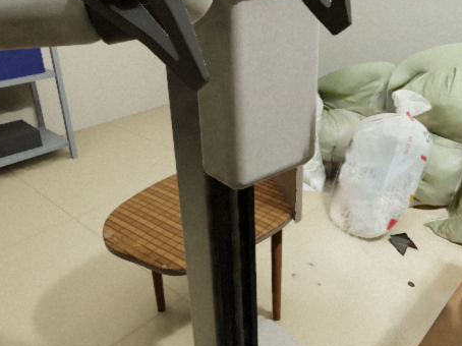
What's the range from the camera to the black scrap? No need to be exact. ~6 feet.
What's the range from the camera to the white printed bag? No need to be exact. ~6 feet.
Longest side of the white printed bag — how long? No need to be exact. ~2 feet.
